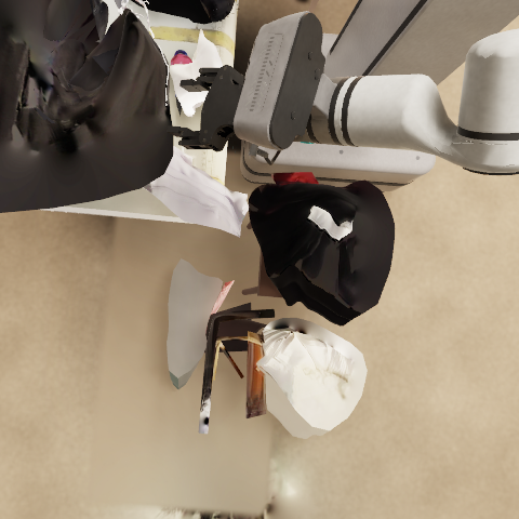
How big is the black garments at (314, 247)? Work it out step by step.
Real size ~ 29.1 cm
Edge pixels: (257, 239), (392, 258)
Size in the image = sqrt((392 - 257)**2 + (258 - 239)**2) = 136 px
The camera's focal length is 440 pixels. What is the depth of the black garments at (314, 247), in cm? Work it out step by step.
Distance = focal length * real size / size in the image = 440 * 29.1 / 136 = 94.1 cm
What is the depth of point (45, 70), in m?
0.620
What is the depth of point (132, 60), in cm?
54.4
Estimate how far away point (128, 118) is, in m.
0.572
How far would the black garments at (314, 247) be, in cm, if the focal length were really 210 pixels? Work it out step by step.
Distance = focal length * real size / size in the image = 210 * 29.1 / 136 = 44.9 cm
